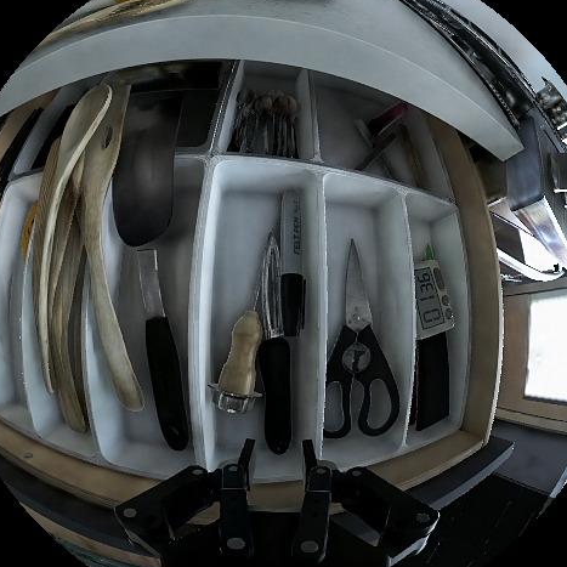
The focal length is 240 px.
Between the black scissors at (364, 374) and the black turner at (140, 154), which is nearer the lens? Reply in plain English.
From the camera's viewpoint, the closer of the black turner at (140, 154) and the black scissors at (364, 374) is the black turner.
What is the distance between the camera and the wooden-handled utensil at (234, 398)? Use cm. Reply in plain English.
From the lens, the wooden-handled utensil at (234, 398) is about 16.4 cm away.
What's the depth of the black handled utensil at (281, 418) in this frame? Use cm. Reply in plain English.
The scene depth at the black handled utensil at (281, 418) is 18.2 cm.
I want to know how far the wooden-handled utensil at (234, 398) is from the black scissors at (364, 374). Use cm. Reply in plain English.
Measured point to point, the wooden-handled utensil at (234, 398) and the black scissors at (364, 374) are 11.9 cm apart.
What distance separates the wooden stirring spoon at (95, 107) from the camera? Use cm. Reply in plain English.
The distance between the lens and the wooden stirring spoon at (95, 107) is 12.2 cm.
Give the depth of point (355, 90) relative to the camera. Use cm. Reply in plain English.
Point (355, 90) sits 28.0 cm from the camera.
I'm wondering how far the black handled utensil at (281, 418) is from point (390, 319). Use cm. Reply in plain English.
The distance from point (390, 319) to the black handled utensil at (281, 418) is 14.2 cm.
